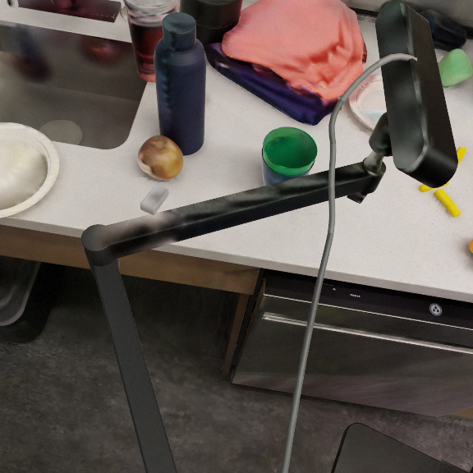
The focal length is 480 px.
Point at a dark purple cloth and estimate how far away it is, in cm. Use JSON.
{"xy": [252, 77], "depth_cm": 86.1}
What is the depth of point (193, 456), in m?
1.353
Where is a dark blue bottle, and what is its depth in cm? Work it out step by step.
Position in the image: (188, 133)
Edge pixels: (157, 96), (205, 96)
Span in the image = 205 − 157 = 48 px
Actual span ≈ 7.0 cm
Depth = focal length × actual span / span in the image = 480 × 7.0 / 48 = 70.0 cm
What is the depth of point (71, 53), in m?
0.952
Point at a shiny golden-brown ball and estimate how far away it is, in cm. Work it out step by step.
Position in the image: (162, 163)
Edge pixels: (144, 142), (178, 175)
Span in the image = √((178 − 144)² + (175 − 142)²) = 47 px
Actual span ≈ 7.0 cm
Depth = focal length × actual span / span in the image = 480 × 7.0 / 47 = 71.5 cm
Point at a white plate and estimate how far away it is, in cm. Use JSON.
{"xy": [20, 155], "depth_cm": 75.0}
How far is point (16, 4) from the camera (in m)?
0.756
